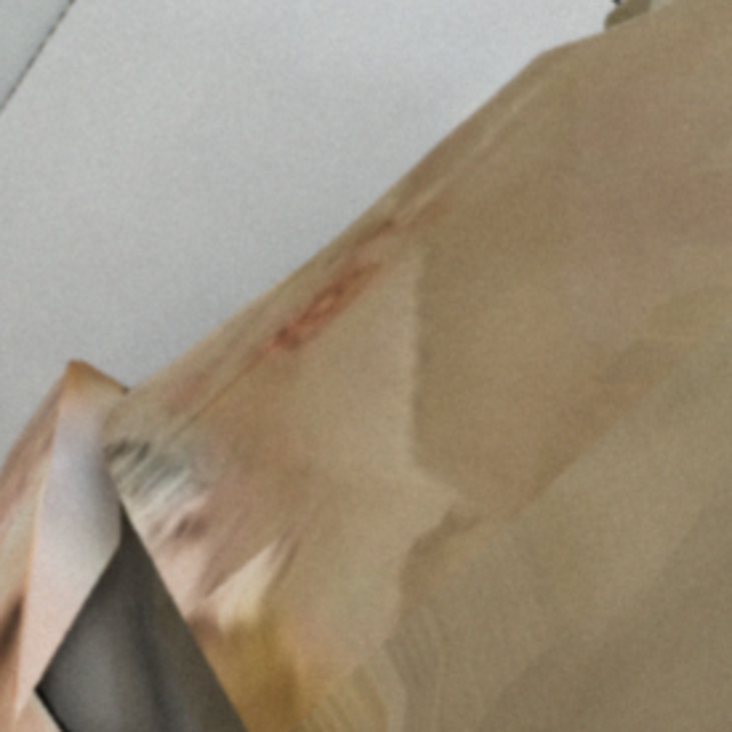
**Could you estimate how far the surface at <554, 192> is from the camera? Use a full sentence.**
Seen from the camera, the surface at <554, 192> lies at a depth of 186mm.

**Could you estimate how far the surface at <544, 451> is from the camera? Use a full sentence.**
Seen from the camera, the surface at <544, 451> lies at a depth of 128mm.

**Could you estimate how far the surface at <275, 358> is from the camera? Use a full sentence.**
Seen from the camera, the surface at <275, 358> lies at a depth of 186mm.

